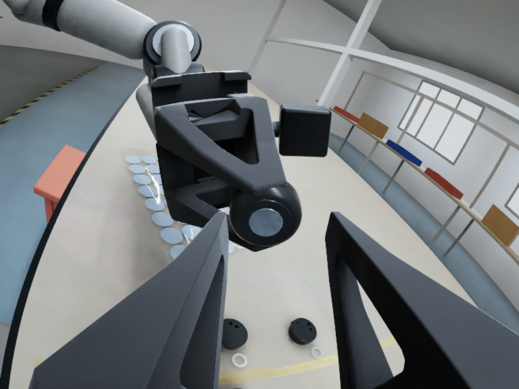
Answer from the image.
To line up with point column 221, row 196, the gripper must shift left.
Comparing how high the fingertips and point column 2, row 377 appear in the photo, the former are higher.
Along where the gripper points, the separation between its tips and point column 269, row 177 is 1.4 centimeters.
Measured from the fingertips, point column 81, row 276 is 20.6 centimeters away.
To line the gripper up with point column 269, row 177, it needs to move 0.3 centimeters left.
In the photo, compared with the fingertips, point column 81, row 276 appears lower.
